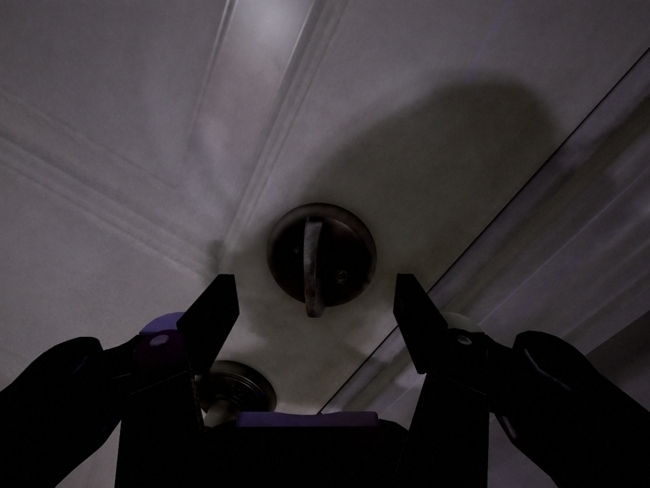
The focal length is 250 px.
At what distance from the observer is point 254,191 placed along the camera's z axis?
0.468 feet

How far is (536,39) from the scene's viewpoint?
0.10 m

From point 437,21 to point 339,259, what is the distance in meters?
0.11

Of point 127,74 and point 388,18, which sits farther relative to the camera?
point 127,74

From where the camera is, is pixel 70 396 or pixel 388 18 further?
pixel 388 18

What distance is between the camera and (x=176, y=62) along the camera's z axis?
122mm

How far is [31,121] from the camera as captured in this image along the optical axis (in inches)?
5.86

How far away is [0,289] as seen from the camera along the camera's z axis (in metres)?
0.20

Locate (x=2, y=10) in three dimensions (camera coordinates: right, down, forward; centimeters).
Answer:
(-15.8, -11.4, 12.5)

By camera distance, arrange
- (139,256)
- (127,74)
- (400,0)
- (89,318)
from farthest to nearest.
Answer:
(89,318)
(139,256)
(127,74)
(400,0)

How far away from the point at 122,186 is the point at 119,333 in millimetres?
116

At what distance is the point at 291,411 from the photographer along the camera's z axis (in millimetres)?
200

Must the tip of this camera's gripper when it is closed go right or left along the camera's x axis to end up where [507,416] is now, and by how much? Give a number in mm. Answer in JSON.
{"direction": "right", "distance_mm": 54}

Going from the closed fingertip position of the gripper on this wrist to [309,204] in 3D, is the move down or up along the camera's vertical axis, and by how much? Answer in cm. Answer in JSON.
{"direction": "up", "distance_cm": 3.9}

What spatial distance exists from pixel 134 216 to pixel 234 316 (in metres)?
0.11

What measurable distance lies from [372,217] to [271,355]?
0.12 metres

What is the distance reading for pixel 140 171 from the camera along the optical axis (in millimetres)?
148

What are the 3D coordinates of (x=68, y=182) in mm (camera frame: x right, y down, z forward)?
(-163, -39, 162)

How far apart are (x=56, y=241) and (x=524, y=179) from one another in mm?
280

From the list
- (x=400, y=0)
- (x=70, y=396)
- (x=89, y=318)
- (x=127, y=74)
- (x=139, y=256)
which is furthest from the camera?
(x=89, y=318)

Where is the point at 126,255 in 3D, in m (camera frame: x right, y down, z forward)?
(-0.131, 0.007, 0.168)

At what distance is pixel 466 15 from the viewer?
0.10m

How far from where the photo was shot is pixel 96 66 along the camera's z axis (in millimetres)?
128

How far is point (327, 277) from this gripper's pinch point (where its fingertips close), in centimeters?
1.4

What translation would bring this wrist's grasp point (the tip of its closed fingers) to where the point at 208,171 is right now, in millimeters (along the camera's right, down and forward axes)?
(-62, -59, 18)

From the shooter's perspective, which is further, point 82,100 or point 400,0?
point 82,100

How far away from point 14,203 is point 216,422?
0.20 metres
